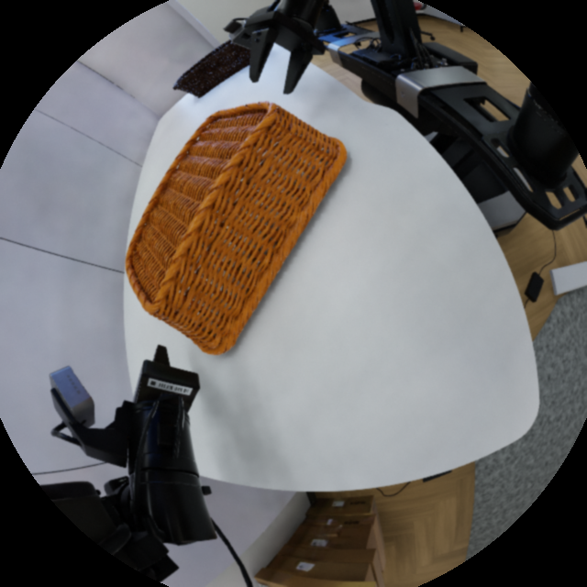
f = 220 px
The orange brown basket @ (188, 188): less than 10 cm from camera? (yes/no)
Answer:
No.
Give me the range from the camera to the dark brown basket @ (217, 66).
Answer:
36.9 cm.
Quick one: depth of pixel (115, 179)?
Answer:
42.0 cm.
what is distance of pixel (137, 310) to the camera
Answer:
34.8 cm.
